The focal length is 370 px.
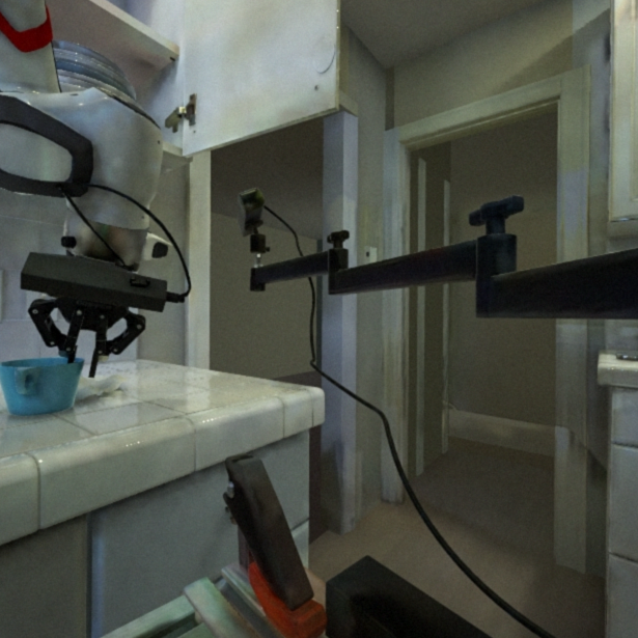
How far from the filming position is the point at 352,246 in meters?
1.807

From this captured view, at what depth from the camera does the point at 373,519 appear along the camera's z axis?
193.5 cm

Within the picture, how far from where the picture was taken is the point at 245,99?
0.702m

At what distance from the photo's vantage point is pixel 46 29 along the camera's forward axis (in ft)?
1.320

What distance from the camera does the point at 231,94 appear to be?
720 mm

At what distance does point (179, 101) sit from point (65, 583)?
0.872m

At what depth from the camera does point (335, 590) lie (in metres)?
0.172

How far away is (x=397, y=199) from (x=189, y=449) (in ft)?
6.168

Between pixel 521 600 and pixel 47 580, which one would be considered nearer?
pixel 47 580

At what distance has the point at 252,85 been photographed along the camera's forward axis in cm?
69.3

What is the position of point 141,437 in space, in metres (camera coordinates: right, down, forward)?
(-0.191, 0.127, 0.400)

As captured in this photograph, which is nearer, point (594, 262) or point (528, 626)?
point (594, 262)

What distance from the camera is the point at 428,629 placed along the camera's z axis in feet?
0.500

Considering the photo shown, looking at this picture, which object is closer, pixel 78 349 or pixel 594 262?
pixel 594 262

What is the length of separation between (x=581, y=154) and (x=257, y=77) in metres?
1.491

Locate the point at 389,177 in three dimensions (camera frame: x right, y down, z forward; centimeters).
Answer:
(39.4, -78.9, 206.7)

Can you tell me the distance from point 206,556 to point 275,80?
29.94 inches

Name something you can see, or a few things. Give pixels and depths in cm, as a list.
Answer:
- crumpled cloth [111,385]: 60.1 cm
